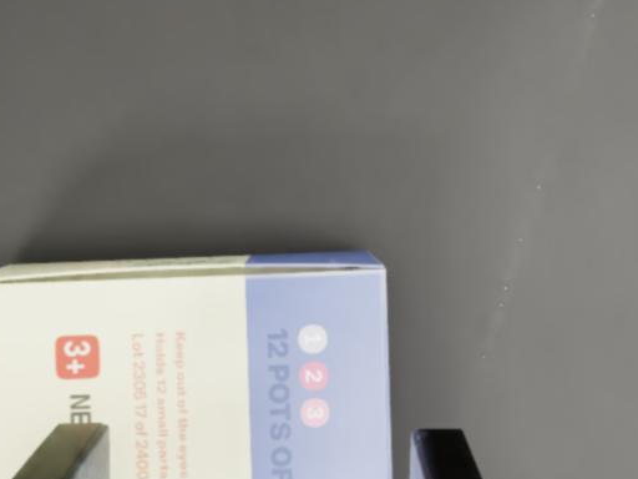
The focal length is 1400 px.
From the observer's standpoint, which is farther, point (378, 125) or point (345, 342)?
point (378, 125)

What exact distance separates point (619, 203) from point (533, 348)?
0.034m

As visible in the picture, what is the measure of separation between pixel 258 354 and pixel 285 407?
0.033 feet

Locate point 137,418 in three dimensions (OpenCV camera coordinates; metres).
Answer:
(-0.030, 0.030, 0.235)

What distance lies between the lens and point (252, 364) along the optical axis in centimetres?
23.6

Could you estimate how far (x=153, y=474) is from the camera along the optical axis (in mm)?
236

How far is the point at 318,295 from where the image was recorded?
23.5 cm

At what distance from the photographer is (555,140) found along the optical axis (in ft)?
0.916

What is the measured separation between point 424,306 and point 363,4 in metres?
0.061

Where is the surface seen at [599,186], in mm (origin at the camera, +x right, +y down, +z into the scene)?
(57, -11, 280)

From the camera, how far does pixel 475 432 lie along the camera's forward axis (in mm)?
282

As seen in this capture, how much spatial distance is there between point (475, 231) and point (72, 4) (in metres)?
0.091

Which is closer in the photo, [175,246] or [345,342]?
[345,342]

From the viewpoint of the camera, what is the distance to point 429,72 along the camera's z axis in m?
0.278

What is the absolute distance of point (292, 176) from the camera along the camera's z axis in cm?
27.8

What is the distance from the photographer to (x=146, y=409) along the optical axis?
235 mm

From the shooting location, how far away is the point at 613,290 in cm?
28.1

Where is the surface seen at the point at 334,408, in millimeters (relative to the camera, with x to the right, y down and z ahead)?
(3, 29, 236)

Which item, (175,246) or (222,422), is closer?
(222,422)
